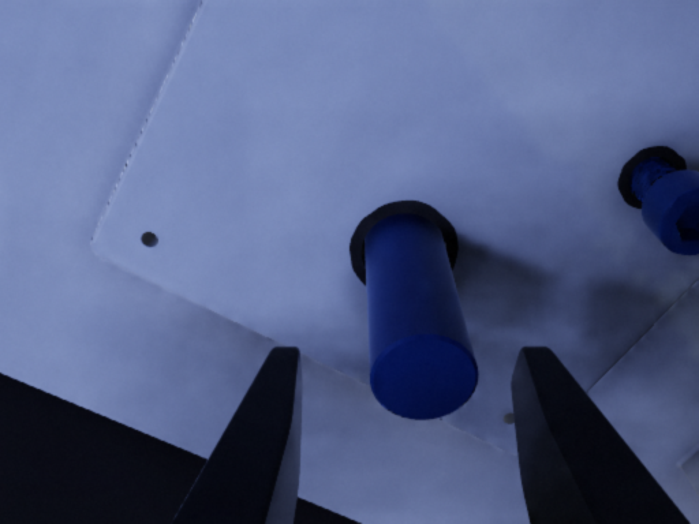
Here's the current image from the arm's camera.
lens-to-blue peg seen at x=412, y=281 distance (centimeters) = 10.6
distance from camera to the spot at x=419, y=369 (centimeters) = 9.6
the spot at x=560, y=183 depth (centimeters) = 12.5
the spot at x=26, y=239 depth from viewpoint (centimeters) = 14.1
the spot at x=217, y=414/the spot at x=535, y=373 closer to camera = spot at x=535, y=373
